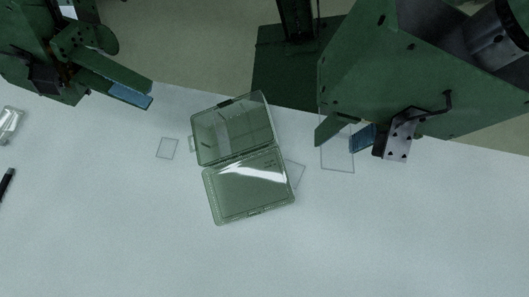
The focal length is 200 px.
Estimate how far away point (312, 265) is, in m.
0.36
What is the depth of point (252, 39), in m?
1.42
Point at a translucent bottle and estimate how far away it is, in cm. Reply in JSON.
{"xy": [7, 123], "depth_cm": 57.4}
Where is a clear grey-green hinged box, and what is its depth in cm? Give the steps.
Position in the image: (249, 172)
Edge pixels: (220, 102), (256, 215)
Size in pixels = sqrt((256 - 220)^2 + (215 - 102)^2) = 119 px
True size: about 24.1 cm
Depth = focal length * true size / size in pixels = 200 * 24.1 / 119 = 40.5 cm
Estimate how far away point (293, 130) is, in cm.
42.0
